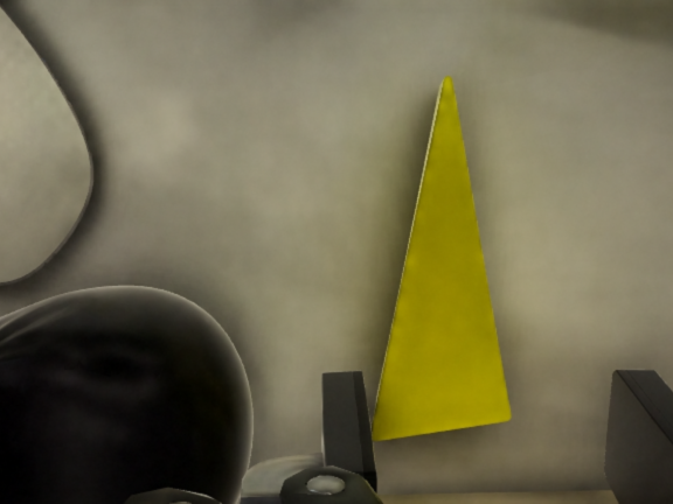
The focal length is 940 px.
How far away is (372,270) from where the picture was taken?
0.191 m

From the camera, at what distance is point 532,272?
0.620ft

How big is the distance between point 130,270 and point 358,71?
0.201 ft

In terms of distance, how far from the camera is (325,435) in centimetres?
14.0

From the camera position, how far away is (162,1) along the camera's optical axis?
185 mm

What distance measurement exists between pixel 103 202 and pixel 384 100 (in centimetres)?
6.0

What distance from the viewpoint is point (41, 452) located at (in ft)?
0.471

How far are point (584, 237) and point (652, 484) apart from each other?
0.056m

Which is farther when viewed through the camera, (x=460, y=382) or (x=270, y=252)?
(x=270, y=252)

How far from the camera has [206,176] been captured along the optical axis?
190mm

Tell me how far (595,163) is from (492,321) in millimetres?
45

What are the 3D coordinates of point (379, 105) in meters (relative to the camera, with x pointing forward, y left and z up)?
(0.186, -0.008, 0.029)

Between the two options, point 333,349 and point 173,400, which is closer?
point 173,400

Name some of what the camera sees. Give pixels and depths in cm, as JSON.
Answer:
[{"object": "yellow wedge block", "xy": [435, 292], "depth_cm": 16.0}]

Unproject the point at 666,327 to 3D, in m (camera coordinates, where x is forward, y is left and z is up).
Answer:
(0.189, -0.065, -0.015)

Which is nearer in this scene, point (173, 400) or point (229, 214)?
point (173, 400)

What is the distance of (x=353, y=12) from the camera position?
184mm

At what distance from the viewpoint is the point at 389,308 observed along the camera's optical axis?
19.1 centimetres
